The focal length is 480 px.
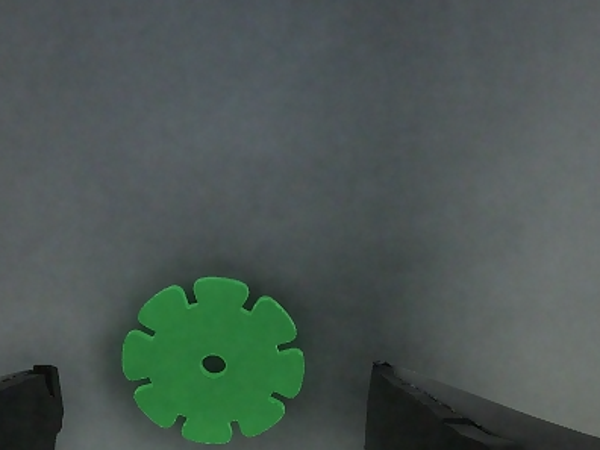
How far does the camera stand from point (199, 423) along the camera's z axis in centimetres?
8.7

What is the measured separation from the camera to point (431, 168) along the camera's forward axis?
3.27 inches

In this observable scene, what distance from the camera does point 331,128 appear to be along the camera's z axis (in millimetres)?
81

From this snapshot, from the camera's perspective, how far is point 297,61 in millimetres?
79

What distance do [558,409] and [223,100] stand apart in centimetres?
8.5

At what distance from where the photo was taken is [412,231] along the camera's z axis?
85mm

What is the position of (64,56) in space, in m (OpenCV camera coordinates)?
(-0.037, -0.026, 0.077)

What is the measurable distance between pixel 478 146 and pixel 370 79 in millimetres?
21

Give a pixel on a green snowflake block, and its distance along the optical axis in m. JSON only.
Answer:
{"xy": [167, 349], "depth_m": 0.084}

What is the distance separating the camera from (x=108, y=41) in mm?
77

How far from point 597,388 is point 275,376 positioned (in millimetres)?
62

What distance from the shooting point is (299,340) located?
0.287 ft

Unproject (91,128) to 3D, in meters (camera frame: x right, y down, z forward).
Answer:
(-0.034, -0.016, 0.079)

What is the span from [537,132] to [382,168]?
0.025 meters

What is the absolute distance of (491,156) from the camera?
0.083 meters
